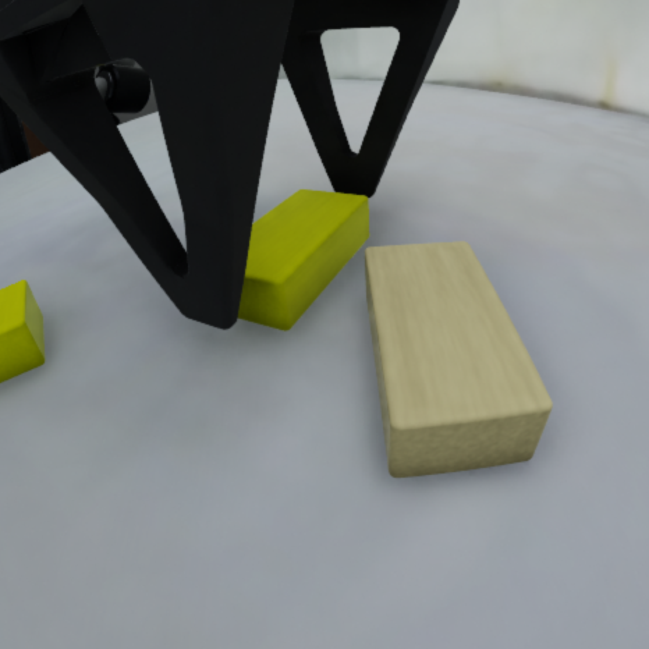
1. In this picture, how far from the camera is the long yellow block @ 333,227?
A) 12.2cm B) 6.0cm C) 2.9cm
A
2. Please identify which of the point at 364,102 and the point at 592,635 is nearest the camera.
A) the point at 592,635 B) the point at 364,102
A
3. Find the real distance, not the image one, between the point at 492,400 and the long yellow block @ 333,227.
A) 7.1cm B) 29.3cm C) 3.5cm D) 14.5cm
A
4. Distance from the point at 348,347 to the plain wooden block @ 472,417?
A) 4.4cm B) 15.7cm C) 8.3cm D) 29.8cm
A
5. Estimate depth: the plain wooden block @ 472,417.
A) 6.6cm B) 4.0cm C) 1.5cm D) 2.5cm
A
